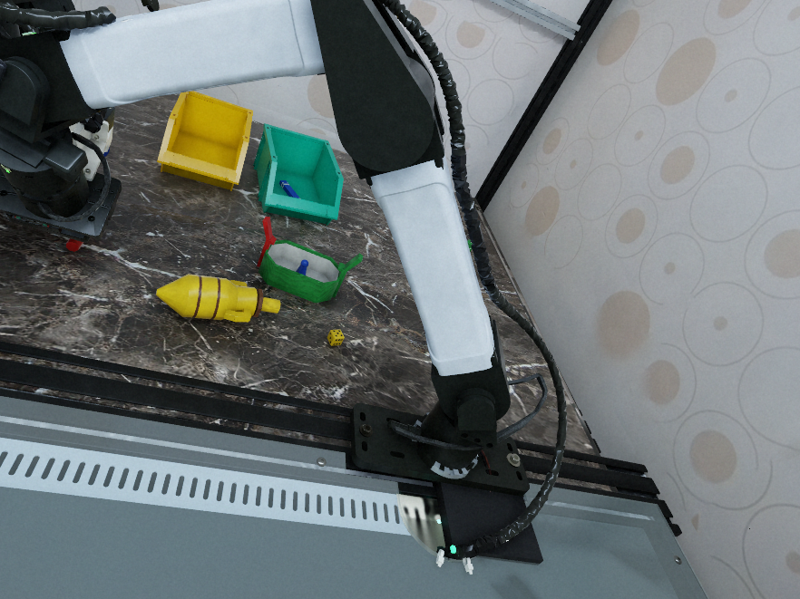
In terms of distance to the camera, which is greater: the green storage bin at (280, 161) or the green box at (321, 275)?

green storage bin

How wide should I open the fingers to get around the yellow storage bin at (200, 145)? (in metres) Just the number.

0.119

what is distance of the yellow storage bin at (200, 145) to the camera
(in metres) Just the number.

0.898

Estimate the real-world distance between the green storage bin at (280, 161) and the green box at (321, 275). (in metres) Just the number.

0.296

